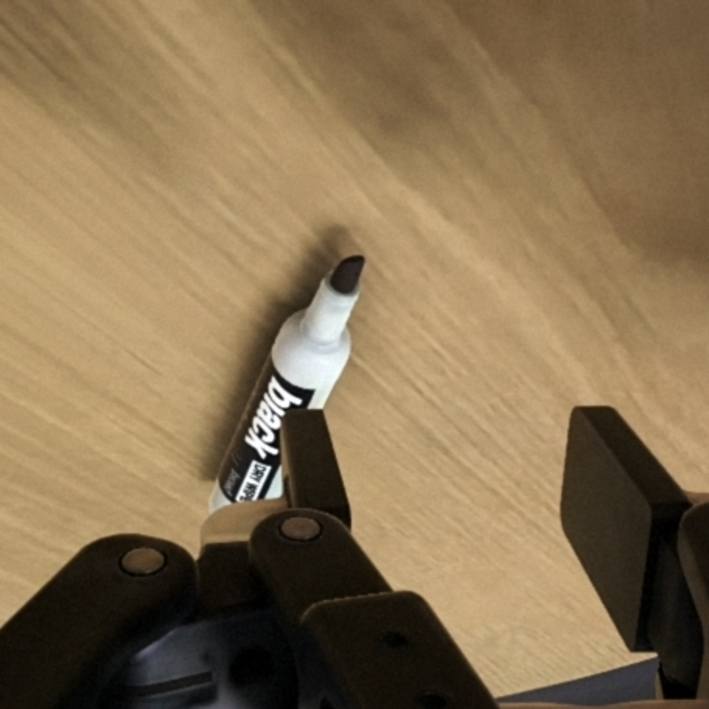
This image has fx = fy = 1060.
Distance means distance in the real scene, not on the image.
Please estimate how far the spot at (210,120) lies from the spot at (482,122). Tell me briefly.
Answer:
Roughly 0.05 meters in a straight line.
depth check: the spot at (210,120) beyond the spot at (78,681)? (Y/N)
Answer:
Y
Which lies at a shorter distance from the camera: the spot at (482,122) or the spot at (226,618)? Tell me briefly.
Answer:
The spot at (226,618), it seems.
